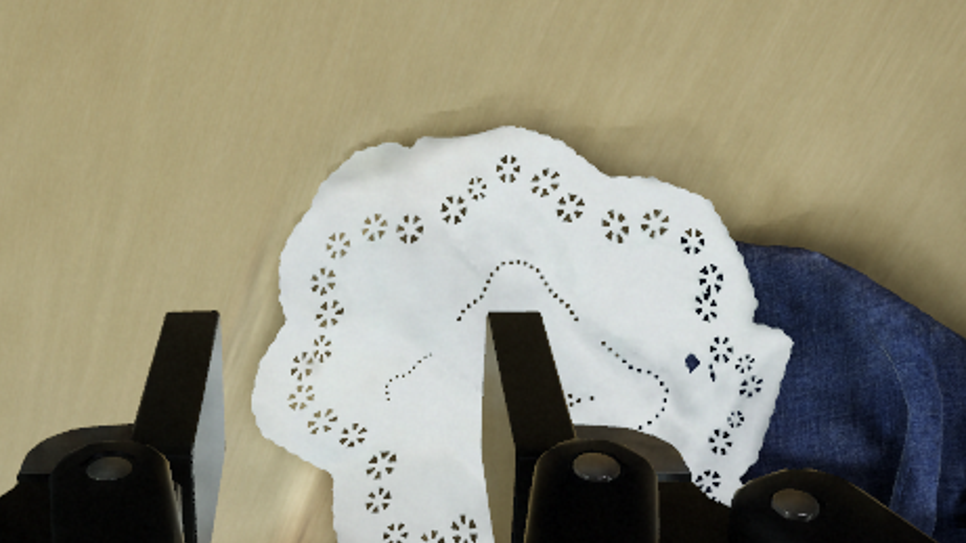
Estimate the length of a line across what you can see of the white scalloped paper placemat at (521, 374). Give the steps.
Actual size ≈ 21.9 cm
Opposite edges: (282, 305), (762, 445)
Size in the image = √((762 - 282)² + (445 - 305)²) = 500 px
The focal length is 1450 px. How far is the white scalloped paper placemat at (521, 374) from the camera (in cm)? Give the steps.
Distance from the camera = focal length × actual size / size in the image = 1450 × 21.9 / 500 = 63.5 cm
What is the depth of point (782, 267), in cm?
60.5
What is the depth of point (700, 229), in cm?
58.3
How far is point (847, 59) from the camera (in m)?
0.573
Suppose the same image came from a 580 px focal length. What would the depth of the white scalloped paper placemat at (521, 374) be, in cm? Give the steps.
Distance from the camera = focal length × actual size / size in the image = 580 × 21.9 / 500 = 25.4 cm
